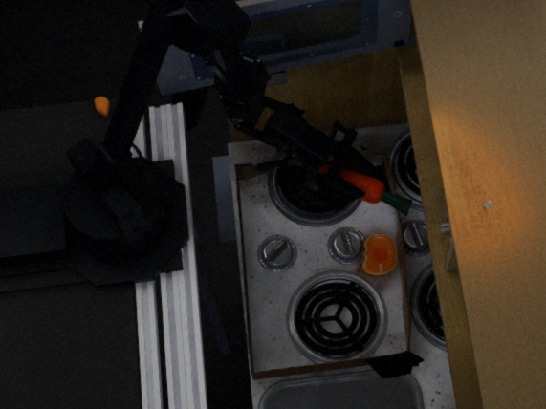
What's the actual width across the orange toy fruit slice in meters? Format: JSON
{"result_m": 0.05}

